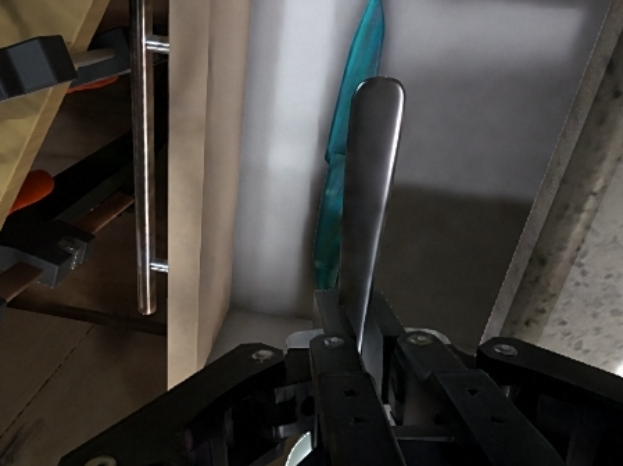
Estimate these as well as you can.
Prompt: Along the viewing direction, how far away is the metal utensil at 365,150? Use m. Number only.
Response: 0.132

Prompt: How distant is the spot at 53,157 from the metal utensil at 365,150? Use m. Number only.
Response: 1.175

Prompt: Depth check: is the spot at 428,409 in front of the spot at 305,212 from the camera's point of view? Write 1 for yes and 0 for no.
Response: 1

Prompt: How far away does the spot at 15,279 sit from the point where this was shot? Use m. Number only.
Response: 0.315

Prompt: I'm trying to figure out if the spot at 429,169 or the spot at 53,157 is closer to the camera. Which?
Response: spot at 429,169

